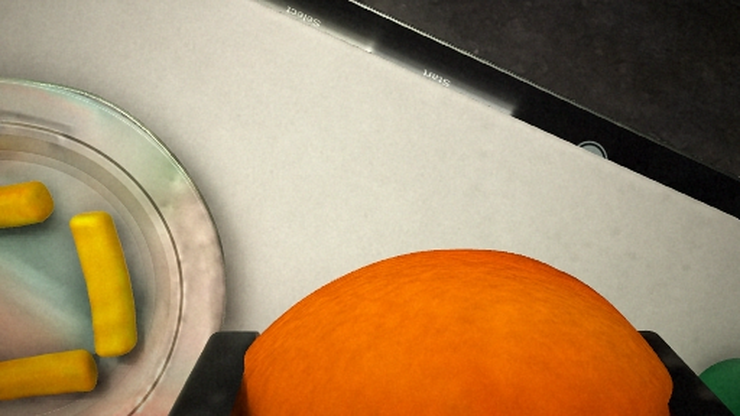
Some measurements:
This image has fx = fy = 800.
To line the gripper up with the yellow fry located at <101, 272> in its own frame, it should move 10.5 centimetres left and 3.6 centimetres down.
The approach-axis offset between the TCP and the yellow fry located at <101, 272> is 16.6 centimetres.
